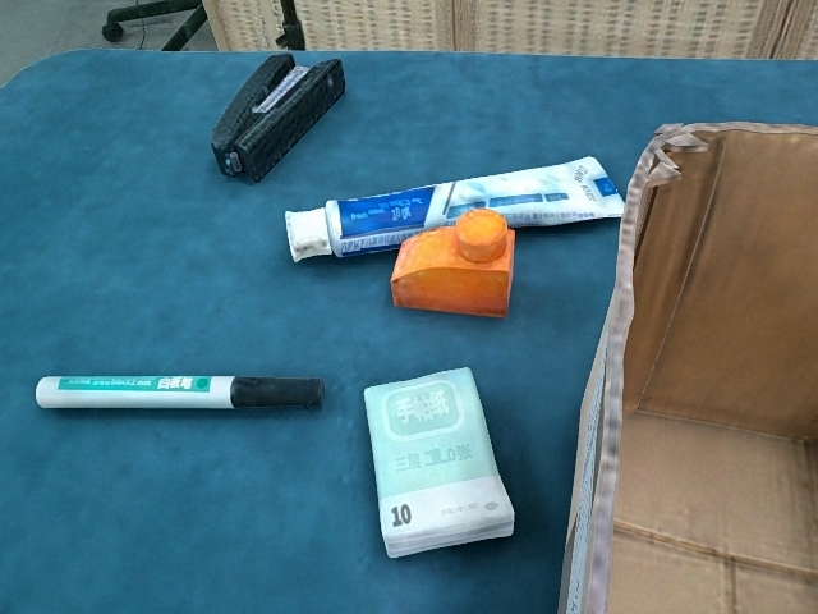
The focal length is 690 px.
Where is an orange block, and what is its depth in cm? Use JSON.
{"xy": [481, 237], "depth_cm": 33.9}
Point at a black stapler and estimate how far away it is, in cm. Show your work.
Pixel: (260, 109)
Endpoints: (245, 82), (302, 137)
Size in pixels = sqrt((302 - 245)**2 + (137 - 82)**2) = 79 px
Actual size ~ 5.8 cm
Depth = focal length * actual size / size in pixels = 690 * 5.8 / 79 = 50.7 cm
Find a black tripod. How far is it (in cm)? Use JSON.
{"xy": [289, 37], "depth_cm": 107.7}
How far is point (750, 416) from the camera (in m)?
0.30
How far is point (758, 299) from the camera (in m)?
0.25
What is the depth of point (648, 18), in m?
1.12
